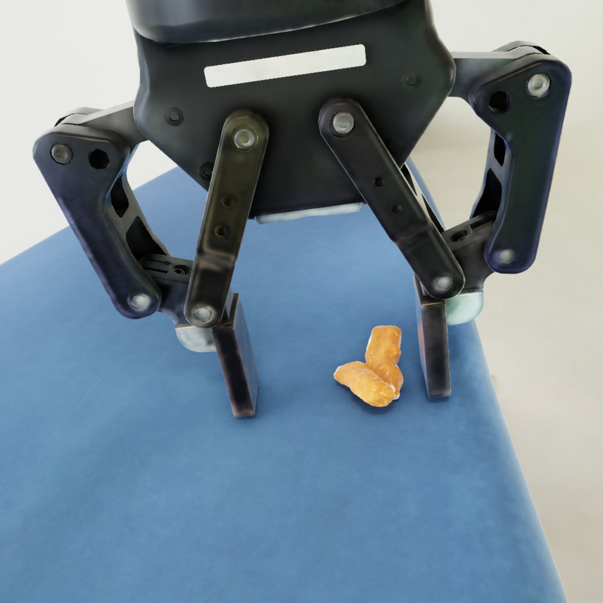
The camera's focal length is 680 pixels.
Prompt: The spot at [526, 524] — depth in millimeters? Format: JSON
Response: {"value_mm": 185}

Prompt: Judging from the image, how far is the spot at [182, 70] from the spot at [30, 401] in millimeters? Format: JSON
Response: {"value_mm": 148}

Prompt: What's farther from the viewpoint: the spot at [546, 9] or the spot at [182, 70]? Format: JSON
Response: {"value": "spot at [546, 9]"}

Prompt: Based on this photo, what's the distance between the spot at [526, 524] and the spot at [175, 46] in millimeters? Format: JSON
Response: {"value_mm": 154}

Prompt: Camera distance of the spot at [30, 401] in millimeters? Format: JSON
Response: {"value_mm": 258}

